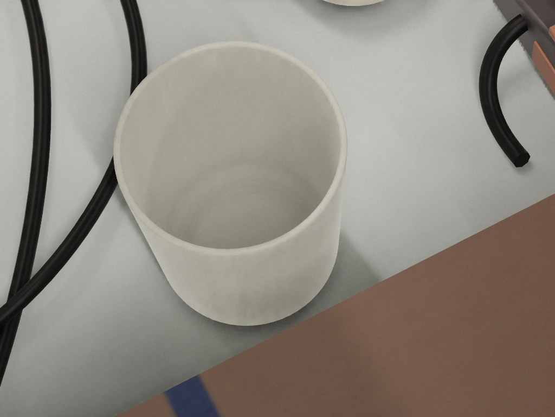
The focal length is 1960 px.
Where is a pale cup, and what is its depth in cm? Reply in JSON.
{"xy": [239, 248], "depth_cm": 51.2}
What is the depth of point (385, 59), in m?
0.620
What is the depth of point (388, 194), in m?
0.602
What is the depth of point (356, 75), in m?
0.618
